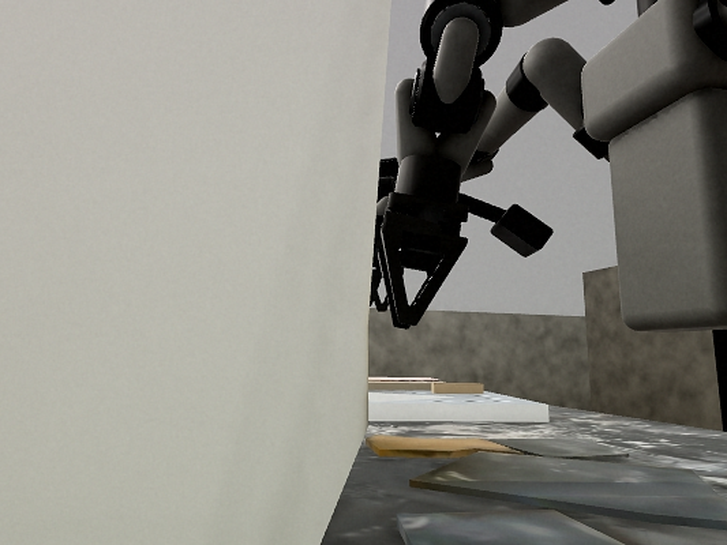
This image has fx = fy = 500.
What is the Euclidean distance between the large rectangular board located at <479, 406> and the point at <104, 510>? 12.4 in
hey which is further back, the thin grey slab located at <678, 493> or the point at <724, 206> the point at <724, 206>
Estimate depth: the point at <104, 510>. 2.8 in
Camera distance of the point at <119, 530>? 2.8 in
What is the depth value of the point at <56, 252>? 3.7 in
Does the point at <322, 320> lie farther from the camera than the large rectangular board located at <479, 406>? no
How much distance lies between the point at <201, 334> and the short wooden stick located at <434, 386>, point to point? 15.2 in
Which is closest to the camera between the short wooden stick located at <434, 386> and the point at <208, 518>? the point at <208, 518>
